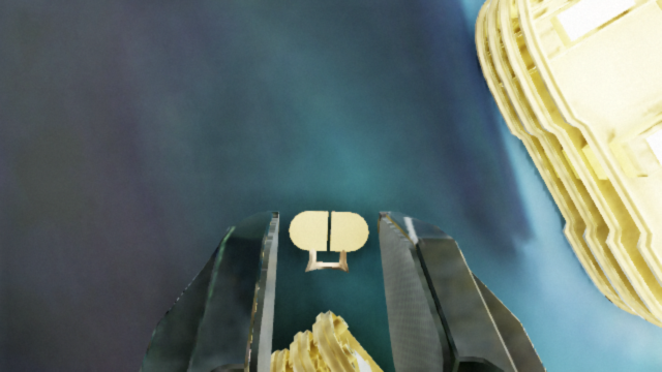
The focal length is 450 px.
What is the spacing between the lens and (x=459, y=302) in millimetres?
65

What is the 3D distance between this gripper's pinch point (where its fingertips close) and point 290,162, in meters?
0.021

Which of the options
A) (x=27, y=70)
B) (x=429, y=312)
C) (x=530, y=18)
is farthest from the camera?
(x=27, y=70)

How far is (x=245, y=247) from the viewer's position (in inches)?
2.93

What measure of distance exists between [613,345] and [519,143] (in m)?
0.064

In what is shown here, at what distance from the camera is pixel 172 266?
0.391 ft

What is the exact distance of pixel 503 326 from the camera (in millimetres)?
70

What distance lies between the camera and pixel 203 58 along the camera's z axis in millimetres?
116

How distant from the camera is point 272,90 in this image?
11.8 cm

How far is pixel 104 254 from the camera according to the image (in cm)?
11.8

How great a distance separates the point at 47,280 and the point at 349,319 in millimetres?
79

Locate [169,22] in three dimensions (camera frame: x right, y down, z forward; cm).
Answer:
(-4.1, -4.1, 11.5)

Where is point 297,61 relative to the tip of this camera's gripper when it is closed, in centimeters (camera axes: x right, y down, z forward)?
(-0.9, -4.1, 0.8)

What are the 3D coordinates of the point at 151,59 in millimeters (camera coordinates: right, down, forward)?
(-45, -32, 115)

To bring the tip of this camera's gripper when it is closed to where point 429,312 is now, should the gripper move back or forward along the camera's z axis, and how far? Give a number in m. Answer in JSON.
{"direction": "back", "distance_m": 0.045}

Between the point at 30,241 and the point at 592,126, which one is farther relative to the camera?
the point at 30,241

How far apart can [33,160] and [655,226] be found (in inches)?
5.73

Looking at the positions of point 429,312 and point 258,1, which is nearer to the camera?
point 429,312

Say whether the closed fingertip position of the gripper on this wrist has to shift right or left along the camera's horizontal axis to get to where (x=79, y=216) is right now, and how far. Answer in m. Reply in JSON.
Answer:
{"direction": "left", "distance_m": 0.065}

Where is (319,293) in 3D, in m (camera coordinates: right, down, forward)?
(-0.003, 0.029, 0.122)

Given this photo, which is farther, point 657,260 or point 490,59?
point 490,59

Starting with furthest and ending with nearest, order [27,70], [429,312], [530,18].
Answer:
[27,70] → [530,18] → [429,312]

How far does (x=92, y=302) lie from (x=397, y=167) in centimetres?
8.7

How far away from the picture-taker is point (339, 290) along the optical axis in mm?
122

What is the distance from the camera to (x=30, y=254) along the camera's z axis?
11.7 centimetres

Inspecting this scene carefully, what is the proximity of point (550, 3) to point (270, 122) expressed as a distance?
0.069 meters

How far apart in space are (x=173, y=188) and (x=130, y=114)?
2.2cm
